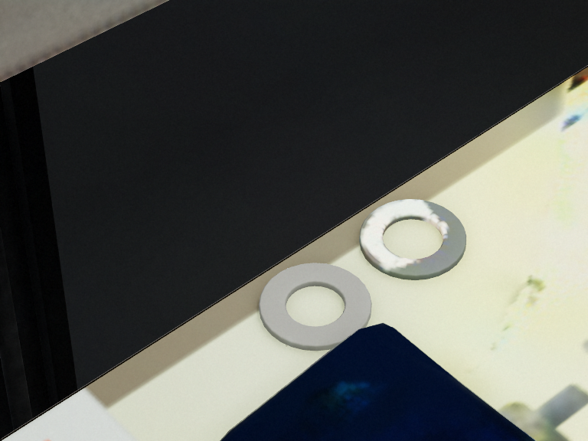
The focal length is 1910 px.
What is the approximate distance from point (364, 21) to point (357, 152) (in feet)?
0.760

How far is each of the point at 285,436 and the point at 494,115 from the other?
1.346 metres

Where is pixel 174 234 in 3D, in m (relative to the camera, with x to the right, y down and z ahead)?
(-0.130, 0.015, 2.073)

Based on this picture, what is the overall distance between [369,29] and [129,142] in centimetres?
34.1

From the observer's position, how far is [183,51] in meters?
2.285

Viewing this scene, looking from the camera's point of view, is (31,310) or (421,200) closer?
(421,200)

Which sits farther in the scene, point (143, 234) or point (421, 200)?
point (143, 234)

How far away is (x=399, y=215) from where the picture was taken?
1034mm

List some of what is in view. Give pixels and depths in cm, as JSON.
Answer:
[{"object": "ring", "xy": [443, 255], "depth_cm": 101.3}]

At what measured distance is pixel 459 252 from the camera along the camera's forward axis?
101.4 cm

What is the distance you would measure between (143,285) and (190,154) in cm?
20.5

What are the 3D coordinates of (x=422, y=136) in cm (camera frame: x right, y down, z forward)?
(14.6, -9.5, 217.8)

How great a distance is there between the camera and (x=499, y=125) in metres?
1.089

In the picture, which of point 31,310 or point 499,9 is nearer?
point 31,310

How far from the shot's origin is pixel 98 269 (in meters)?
2.038

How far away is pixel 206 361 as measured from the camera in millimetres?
968

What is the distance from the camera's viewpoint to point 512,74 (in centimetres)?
225.1

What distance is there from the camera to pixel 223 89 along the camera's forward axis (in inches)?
88.09
